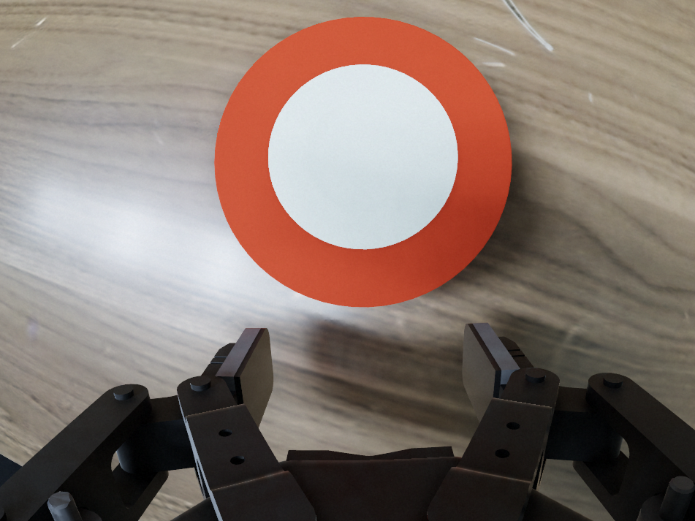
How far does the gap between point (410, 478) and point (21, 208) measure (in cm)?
20.5

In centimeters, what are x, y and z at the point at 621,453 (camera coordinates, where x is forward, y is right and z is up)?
(10.1, 6.8, -4.8)

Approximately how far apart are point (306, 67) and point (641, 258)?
15.3 centimetres

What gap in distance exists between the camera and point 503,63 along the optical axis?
0.585 ft

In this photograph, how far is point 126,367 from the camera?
188mm

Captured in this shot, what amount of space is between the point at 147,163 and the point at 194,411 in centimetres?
12.3

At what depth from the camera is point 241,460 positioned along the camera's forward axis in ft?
0.244

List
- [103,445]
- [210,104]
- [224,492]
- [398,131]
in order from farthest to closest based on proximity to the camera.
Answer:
[210,104] > [398,131] > [103,445] > [224,492]

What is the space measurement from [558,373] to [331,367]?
0.093m

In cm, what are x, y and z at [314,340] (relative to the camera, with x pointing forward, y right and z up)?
(18.4, -1.3, -3.1)

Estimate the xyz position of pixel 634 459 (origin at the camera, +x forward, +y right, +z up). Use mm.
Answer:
(80, 57, -40)

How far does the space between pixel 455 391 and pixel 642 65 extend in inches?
6.49

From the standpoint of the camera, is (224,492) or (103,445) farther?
(103,445)

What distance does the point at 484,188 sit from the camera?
13.8 centimetres

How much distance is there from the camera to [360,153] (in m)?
0.140

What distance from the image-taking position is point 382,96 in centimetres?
13.8

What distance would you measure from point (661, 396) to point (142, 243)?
234 millimetres

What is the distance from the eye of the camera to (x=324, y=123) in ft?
0.459

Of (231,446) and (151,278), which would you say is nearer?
(231,446)

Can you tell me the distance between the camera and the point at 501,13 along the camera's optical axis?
0.583 feet

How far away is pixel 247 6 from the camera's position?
7.15 inches

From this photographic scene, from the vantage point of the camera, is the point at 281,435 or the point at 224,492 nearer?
the point at 224,492

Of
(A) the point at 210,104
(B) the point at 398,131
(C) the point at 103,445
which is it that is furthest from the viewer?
(A) the point at 210,104
